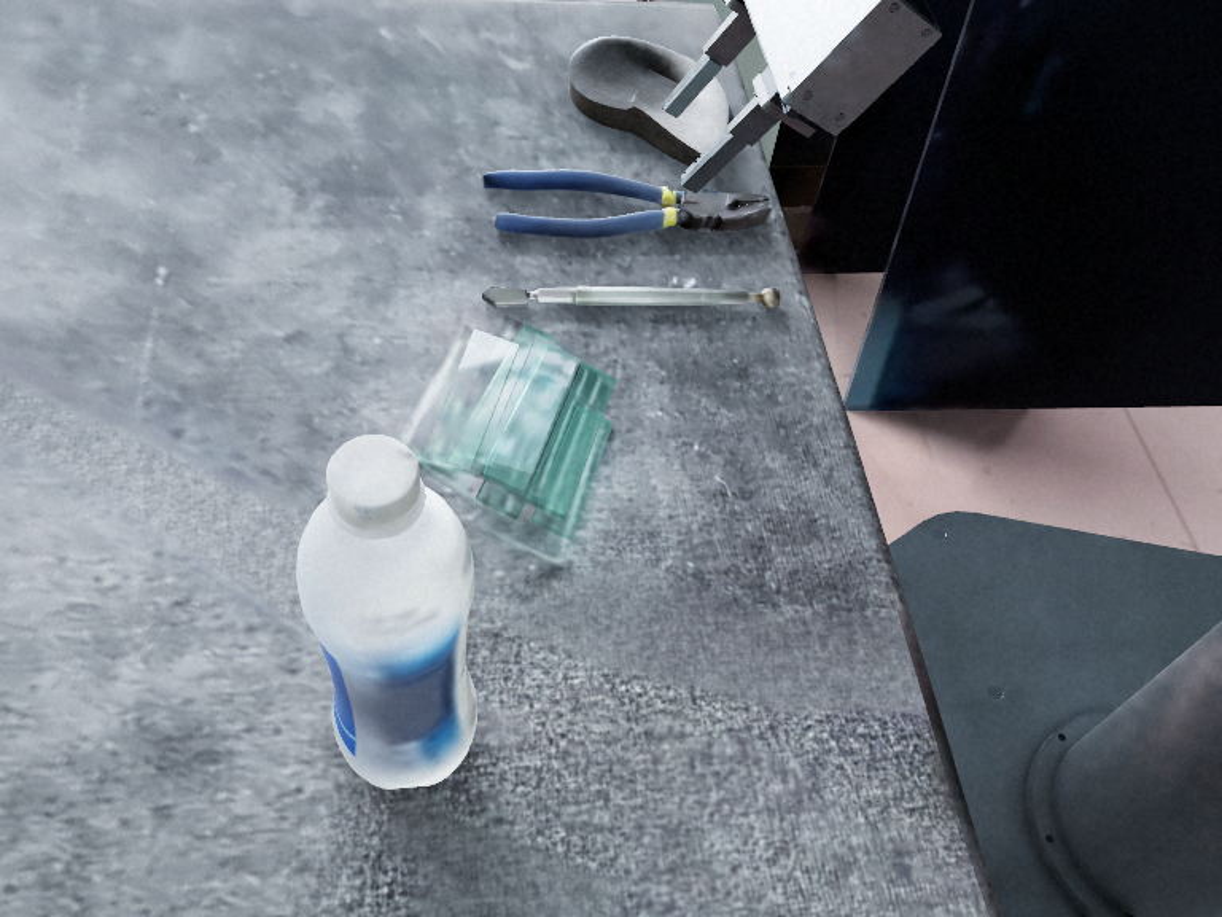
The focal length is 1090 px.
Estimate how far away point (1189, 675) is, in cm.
71.7
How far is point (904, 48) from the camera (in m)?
0.551
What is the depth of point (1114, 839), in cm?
79.3
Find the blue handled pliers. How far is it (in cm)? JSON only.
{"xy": [713, 210], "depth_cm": 72.3}
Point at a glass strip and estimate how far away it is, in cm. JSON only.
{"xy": [549, 379], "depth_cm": 62.1}
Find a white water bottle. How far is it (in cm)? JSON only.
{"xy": [396, 639], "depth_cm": 35.9}
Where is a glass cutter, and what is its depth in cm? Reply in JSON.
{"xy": [548, 295], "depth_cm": 66.7}
